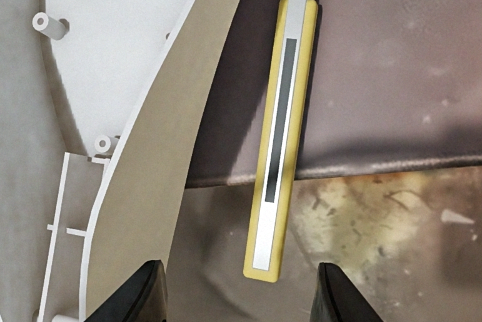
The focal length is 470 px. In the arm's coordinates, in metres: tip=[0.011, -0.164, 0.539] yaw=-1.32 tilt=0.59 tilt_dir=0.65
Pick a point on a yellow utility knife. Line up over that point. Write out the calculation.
Yellow utility knife: at (286, 83)
Where the gripper would land: (353, 184)
Offset right in the image: about -0.003 m
Offset up in the image: about 0.053 m
Image right, in the arm's axes = (cos(yaw), sin(yaw)) = (cos(-1.32), sin(-1.32)) = (0.248, -0.969)
Image up, in the arm's axes = (-sin(yaw), cos(yaw)) = (0.969, 0.248)
Move = offset right * image right + offset up * image up = -0.003 * (0.248, -0.969) + 0.053 * (0.969, 0.248) = (0.051, 0.016) m
Goal = tip + move = (0.011, -0.164) + (0.051, 0.016) = (0.062, -0.148) m
Distance to move = sqrt(0.051^2 + 0.016^2) = 0.053 m
Already lined up (within 0.02 m)? 0.053 >= 0.02, so no
